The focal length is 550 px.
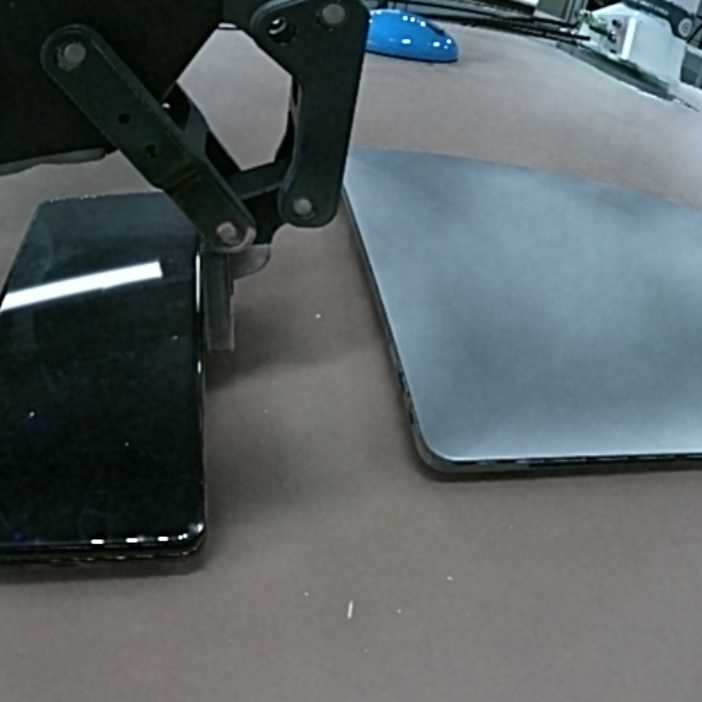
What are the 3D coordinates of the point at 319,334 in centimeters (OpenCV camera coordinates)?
(-1.1, -0.6, 19.9)

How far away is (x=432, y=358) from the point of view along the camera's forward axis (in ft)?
0.58

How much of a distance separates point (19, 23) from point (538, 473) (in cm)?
18.3

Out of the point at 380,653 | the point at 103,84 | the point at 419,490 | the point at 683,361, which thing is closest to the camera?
the point at 103,84

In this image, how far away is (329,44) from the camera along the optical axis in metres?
0.10

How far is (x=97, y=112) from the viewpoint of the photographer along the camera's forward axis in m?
0.10

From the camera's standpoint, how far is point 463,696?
0.11m

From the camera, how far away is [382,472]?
0.521 ft

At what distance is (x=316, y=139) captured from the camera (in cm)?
11.8

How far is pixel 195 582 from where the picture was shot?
12.6cm

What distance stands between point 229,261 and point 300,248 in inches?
3.93

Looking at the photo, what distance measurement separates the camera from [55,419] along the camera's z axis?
129mm

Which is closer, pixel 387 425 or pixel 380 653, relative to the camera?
pixel 380 653

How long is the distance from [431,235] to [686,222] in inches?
8.22

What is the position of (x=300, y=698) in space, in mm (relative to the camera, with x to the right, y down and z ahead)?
(-11, 79, 108)

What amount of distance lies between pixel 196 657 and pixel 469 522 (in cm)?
8.4

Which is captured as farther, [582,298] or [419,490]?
[582,298]
